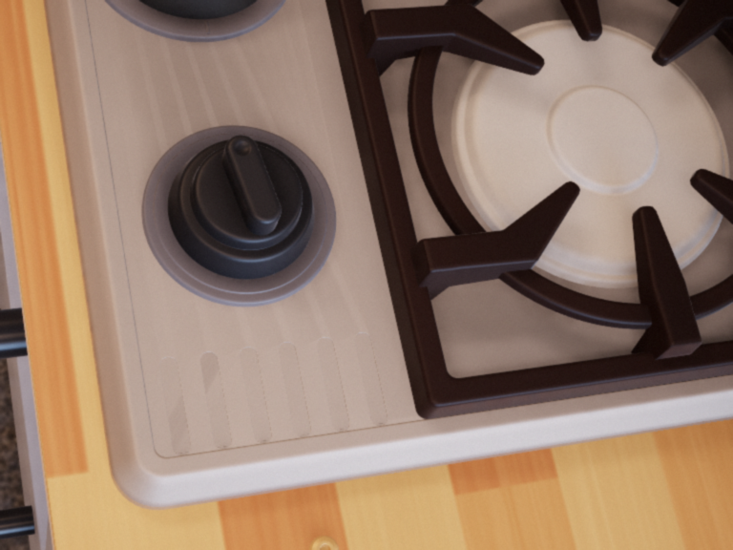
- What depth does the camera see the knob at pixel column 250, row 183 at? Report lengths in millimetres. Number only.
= 310
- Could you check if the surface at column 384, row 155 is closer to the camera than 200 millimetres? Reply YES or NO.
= NO
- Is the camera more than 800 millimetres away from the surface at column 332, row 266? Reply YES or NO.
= NO
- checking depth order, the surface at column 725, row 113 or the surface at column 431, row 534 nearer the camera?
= surface at column 431, row 534
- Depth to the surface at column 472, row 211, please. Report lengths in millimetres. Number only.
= 347
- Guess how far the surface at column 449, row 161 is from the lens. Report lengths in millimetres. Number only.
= 351
